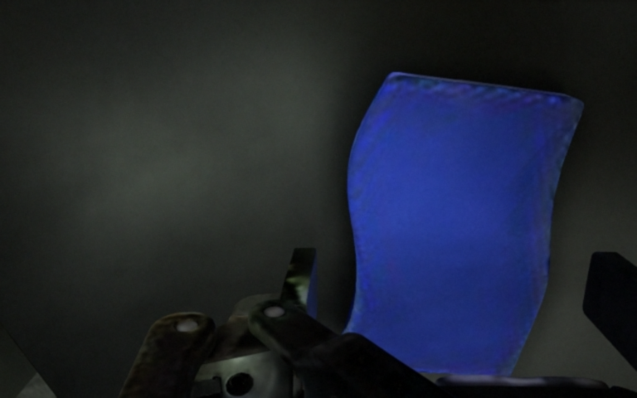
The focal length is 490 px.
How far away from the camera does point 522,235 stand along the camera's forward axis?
173 mm

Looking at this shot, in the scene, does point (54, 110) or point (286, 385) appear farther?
point (54, 110)

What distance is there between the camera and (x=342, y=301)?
206 mm

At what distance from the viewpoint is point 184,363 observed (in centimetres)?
9.2

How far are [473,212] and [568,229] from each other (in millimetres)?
48

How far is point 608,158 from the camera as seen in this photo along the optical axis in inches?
7.02

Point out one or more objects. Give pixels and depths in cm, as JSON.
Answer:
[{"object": "blue sponge", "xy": [457, 183], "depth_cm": 16.6}]

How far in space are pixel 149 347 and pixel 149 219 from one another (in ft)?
0.356

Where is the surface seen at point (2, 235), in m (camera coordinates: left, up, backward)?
(0.132, -0.015, -0.204)

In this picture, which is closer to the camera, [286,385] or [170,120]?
[286,385]

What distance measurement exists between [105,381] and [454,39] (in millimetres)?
212

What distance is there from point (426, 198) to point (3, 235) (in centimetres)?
17.3

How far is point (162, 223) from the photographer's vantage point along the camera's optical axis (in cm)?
19.8

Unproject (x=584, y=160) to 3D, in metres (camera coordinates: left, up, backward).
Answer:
(-0.097, 0.014, -0.179)

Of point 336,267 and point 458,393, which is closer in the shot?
point 458,393

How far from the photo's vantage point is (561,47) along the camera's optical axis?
16.6 cm

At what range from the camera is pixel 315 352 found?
0.089 m

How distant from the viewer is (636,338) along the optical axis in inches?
4.99
